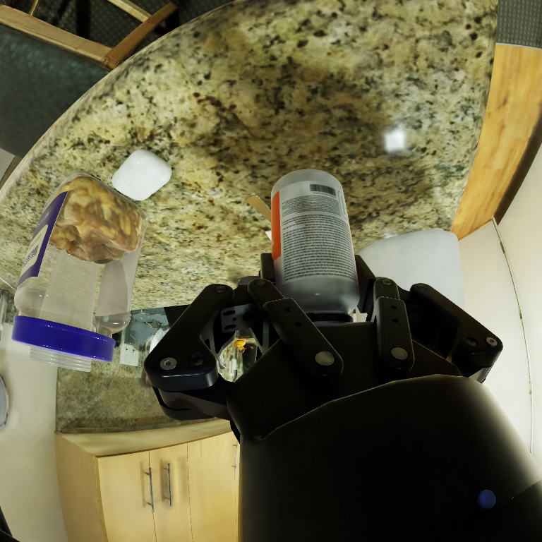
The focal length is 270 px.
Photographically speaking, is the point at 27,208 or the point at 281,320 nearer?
the point at 281,320

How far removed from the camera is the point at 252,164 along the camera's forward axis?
23.6 cm

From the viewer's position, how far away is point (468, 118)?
163mm

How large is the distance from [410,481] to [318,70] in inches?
8.03

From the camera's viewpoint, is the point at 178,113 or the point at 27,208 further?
the point at 27,208

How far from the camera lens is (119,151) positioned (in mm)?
206

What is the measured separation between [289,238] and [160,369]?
0.097 meters

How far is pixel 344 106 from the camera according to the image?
0.174 metres

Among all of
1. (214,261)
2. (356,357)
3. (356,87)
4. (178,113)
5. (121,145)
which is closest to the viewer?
(356,357)

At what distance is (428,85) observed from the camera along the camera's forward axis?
145 millimetres

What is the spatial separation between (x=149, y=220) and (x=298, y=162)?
196 millimetres

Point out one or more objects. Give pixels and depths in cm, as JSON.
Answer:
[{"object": "clear jar", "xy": [91, 241], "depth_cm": 21.6}, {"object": "bottle", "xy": [320, 221], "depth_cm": 14.5}]

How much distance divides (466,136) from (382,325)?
0.214 metres

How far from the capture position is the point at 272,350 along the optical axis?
0.091 m

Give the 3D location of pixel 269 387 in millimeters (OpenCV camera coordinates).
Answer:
(0, 34, 76)

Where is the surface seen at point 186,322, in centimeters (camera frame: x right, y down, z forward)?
(-3.2, 1.9, 9.8)

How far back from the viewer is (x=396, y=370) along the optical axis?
7.4 centimetres

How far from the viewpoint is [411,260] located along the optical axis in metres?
0.327
